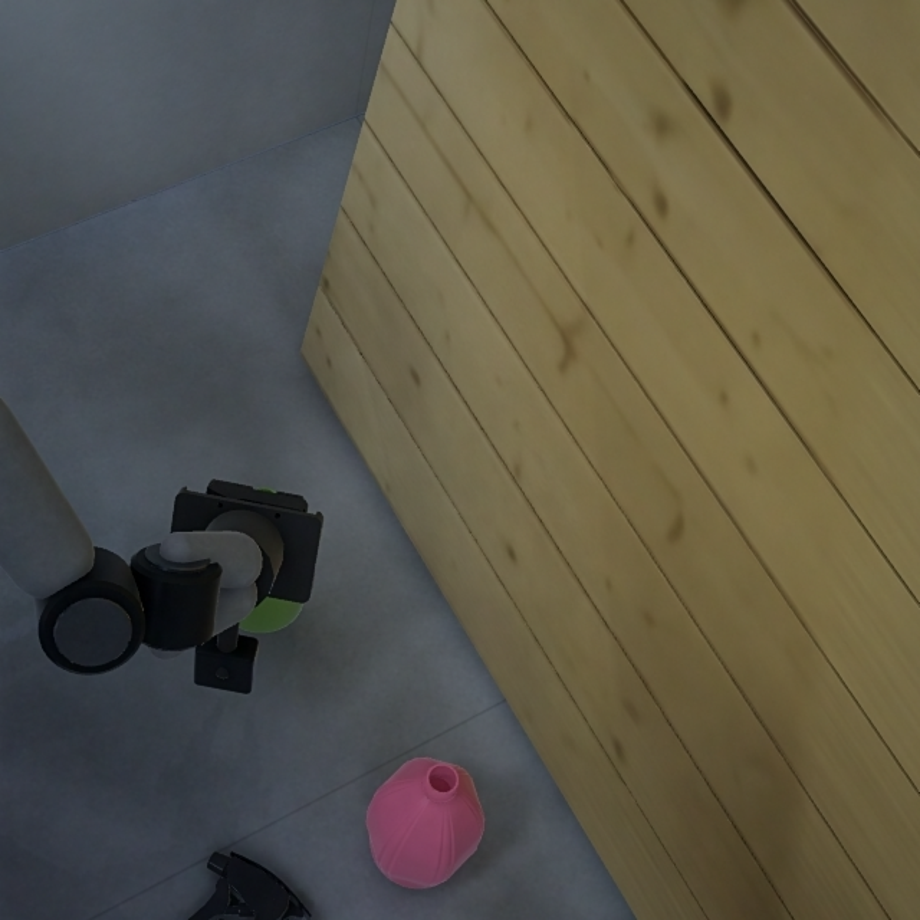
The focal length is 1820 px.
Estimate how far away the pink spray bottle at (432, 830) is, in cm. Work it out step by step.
True span ≈ 8.6 cm
Endpoints: (385, 783), (464, 862)
Apparent span = √((464 - 385)² + (862 - 783)²) = 112 px
Depth = focal length × true span / apparent span = 1820 × 8.6 / 112 = 139.8 cm
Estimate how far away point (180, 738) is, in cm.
142.8
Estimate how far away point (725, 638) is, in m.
1.16
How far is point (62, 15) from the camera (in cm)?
144.5
